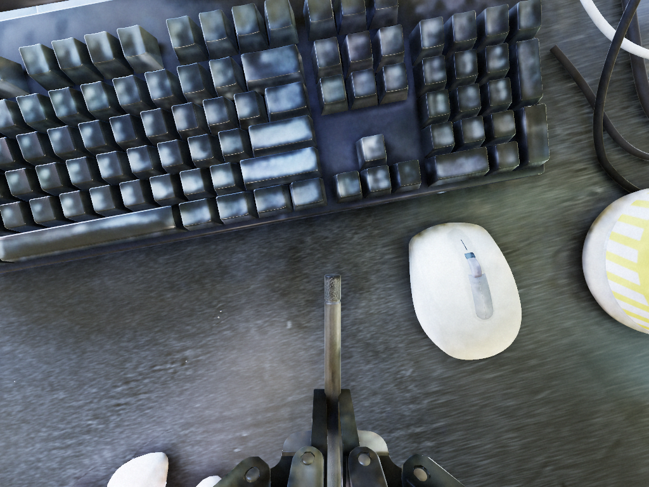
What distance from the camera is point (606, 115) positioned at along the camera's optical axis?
0.540 feet

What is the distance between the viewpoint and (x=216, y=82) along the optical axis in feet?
0.42

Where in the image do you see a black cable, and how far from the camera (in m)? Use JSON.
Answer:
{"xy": [625, 20], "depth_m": 0.127}

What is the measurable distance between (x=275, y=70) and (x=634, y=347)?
322 mm

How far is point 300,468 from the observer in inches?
3.03

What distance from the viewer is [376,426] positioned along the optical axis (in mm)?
166

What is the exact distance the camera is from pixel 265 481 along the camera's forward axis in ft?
0.24

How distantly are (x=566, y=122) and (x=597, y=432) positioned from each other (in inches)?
9.36

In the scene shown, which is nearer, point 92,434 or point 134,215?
point 134,215

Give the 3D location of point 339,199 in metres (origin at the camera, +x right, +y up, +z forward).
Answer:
(0.010, 0.028, 0.139)

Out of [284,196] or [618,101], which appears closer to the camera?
[284,196]

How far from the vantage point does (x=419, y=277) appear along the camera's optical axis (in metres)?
0.15

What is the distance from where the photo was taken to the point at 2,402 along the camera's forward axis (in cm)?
17.0

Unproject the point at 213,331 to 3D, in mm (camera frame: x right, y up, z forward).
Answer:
(-87, -68, 169)

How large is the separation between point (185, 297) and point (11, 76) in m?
0.17

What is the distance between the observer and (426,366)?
0.17 m

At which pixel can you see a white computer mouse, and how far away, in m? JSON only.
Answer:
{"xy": [447, 305], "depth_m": 0.137}

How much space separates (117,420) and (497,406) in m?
0.29

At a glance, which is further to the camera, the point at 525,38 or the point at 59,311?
the point at 59,311
